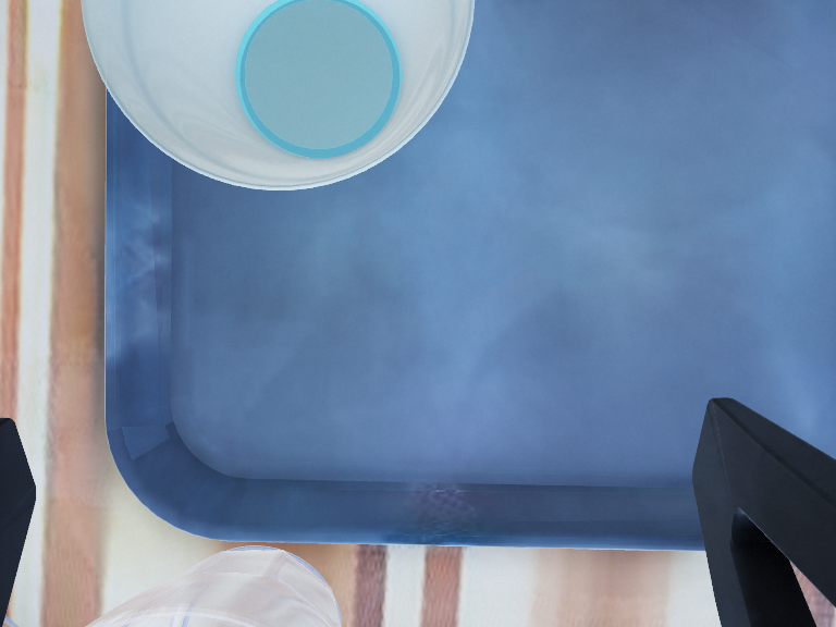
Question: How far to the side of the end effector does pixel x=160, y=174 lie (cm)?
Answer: Left 6.2 cm

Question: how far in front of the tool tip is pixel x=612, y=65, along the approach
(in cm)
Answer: About 15.1 cm

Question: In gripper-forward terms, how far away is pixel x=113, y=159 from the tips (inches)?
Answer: About 5.0 in

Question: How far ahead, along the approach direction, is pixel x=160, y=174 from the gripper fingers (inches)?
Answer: About 5.2 in

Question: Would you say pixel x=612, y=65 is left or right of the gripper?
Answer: Right

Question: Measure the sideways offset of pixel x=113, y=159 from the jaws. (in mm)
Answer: Left 72 mm

